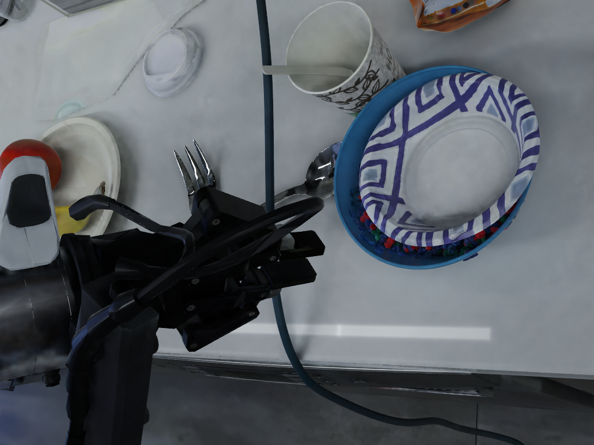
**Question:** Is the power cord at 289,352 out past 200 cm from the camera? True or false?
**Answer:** false

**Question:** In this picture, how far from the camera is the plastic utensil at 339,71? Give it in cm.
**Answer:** 65.4 cm

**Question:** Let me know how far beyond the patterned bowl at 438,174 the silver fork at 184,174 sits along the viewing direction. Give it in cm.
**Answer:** 22.0 cm

